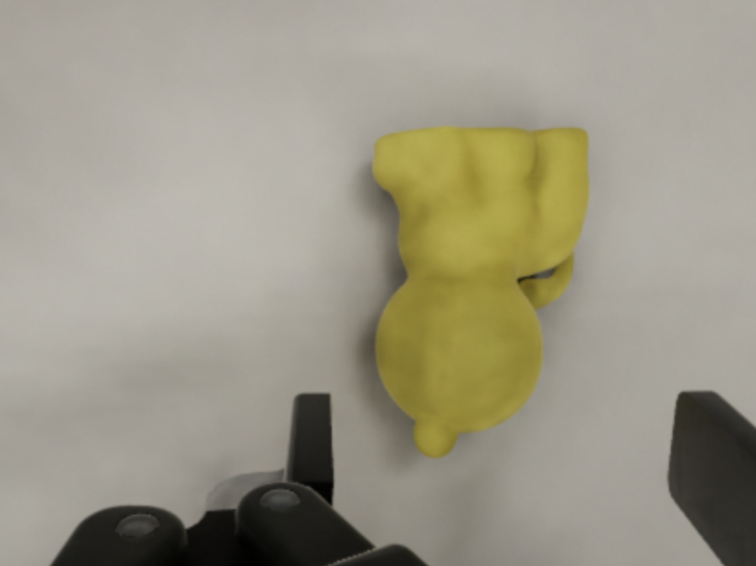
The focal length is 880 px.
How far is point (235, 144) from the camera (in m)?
0.24
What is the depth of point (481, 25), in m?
0.27
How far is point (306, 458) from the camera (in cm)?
13.4
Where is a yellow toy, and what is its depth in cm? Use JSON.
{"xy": [535, 199], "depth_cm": 23.5}
